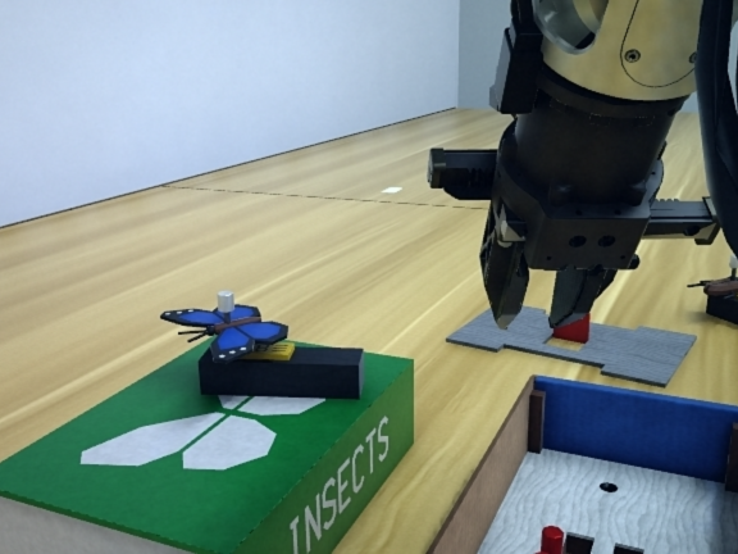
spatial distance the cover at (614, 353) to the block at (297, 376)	32.7 cm
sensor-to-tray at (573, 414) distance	47.6 cm
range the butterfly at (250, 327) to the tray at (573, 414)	20.4 cm
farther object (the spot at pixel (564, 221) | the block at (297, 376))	the block at (297, 376)
